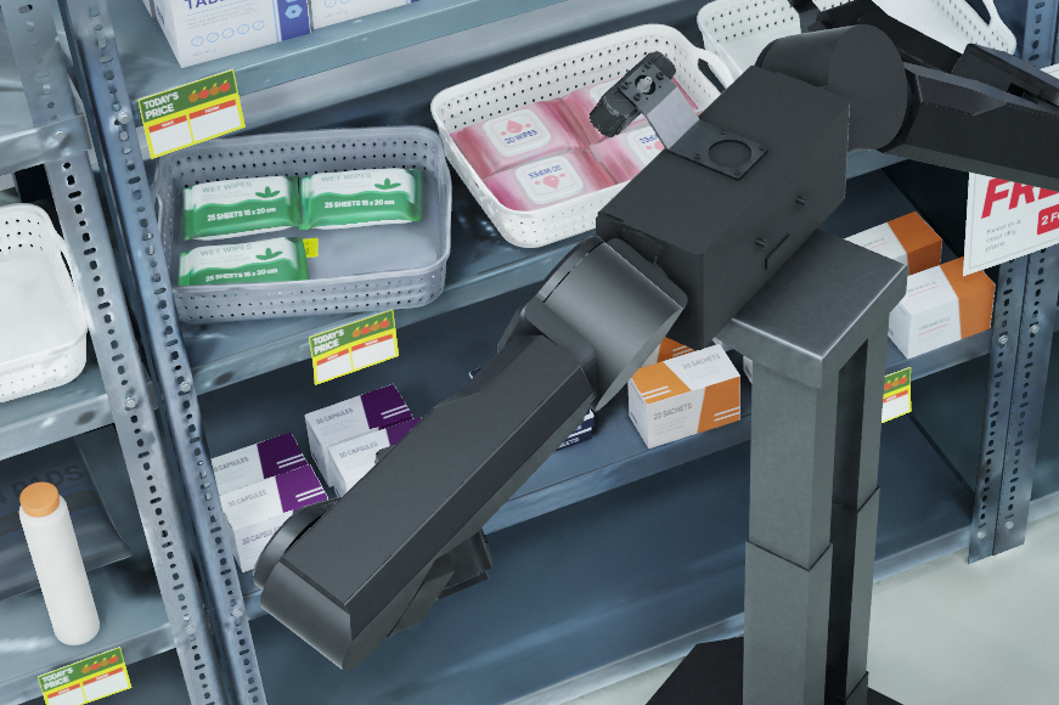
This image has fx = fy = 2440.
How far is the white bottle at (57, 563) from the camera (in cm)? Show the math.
Actual span: about 5.4 cm
Edges: (35, 570), (81, 557)
Span in the image = sqrt((81 - 35)^2 + (570 - 557)^2) = 48 px
Depth = focal length * actual span / span in the image = 2440 * 5.4 / 48 = 274.5 cm
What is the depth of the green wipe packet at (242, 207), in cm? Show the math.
Actual span: about 13.5 cm
Edges: (183, 213), (298, 202)
Span in the image = sqrt((298 - 183)^2 + (213 - 202)^2) = 116 px
Depth = focal length * actual span / span in the image = 2440 * 13.5 / 116 = 284.0 cm
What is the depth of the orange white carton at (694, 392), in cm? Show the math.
Actual span: about 15.7 cm
Edges: (628, 413), (740, 378)
Span in the image = sqrt((740 - 628)^2 + (413 - 378)^2) = 117 px
Depth = focal length * actual span / span in the image = 2440 * 15.7 / 117 = 327.4 cm
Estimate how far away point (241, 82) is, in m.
2.467
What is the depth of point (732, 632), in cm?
347.7
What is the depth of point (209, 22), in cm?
242.8
